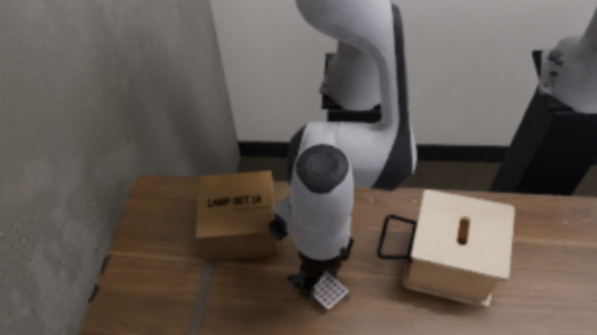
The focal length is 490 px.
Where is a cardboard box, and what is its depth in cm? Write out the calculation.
Location: (240, 218)
Edge pixels: (232, 174), (237, 257)
Span in pixels = sqrt((237 - 232)^2 + (257 - 174)^2) = 83 px
True span ≈ 17.0 cm
Distance from the camera = focal length * true span / span in pixels = 490 * 17.0 / 83 = 100.4 cm
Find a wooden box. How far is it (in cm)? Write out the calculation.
Location: (487, 236)
Edge pixels: (449, 298), (474, 199)
Span in pixels = sqrt((474 - 449)^2 + (298 - 199)^2) = 102 px
True span ≈ 18.2 cm
Distance from the camera = focal length * true span / span in pixels = 490 * 18.2 / 102 = 87.4 cm
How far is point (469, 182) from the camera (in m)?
2.05
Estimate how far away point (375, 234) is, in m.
0.98
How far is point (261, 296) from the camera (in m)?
0.94
